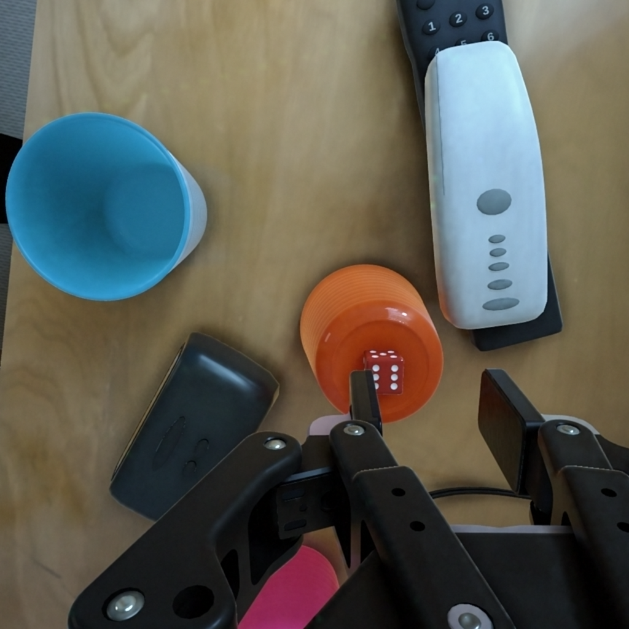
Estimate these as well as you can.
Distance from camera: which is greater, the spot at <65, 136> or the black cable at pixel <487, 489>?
The black cable at pixel <487, 489>, it's more distant.
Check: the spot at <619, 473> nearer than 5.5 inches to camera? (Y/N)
Y
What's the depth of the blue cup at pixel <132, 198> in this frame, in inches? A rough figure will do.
11 inches from the camera.
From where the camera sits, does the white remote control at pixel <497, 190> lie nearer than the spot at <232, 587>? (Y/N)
N
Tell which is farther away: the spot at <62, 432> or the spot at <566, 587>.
The spot at <62, 432>.
